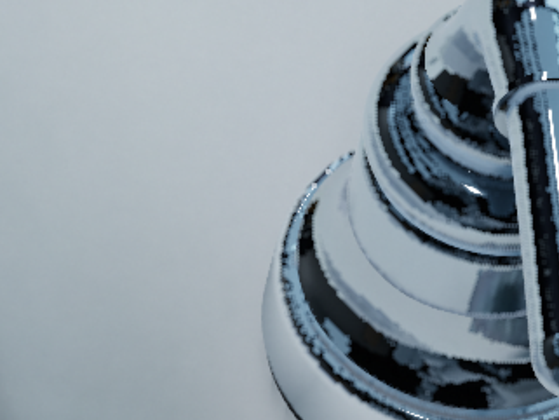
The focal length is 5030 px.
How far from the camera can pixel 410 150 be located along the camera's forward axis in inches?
26.63

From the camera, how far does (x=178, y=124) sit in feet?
2.44

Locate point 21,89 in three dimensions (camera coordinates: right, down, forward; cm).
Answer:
(-3.8, -1.8, 74.3)

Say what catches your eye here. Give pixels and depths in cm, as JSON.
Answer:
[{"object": "chrome faucet handle", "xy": [493, 110], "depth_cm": 64.8}]

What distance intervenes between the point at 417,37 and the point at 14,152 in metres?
0.08

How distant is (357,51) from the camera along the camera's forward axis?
2.480 feet

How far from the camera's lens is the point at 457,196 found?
2.210ft

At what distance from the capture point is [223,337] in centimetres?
72.1

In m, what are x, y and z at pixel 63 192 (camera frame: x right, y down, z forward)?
(-0.031, -0.003, 0.733)

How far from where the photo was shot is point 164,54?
2.463ft

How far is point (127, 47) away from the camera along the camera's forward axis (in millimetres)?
751

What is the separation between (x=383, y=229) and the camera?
2.250 ft
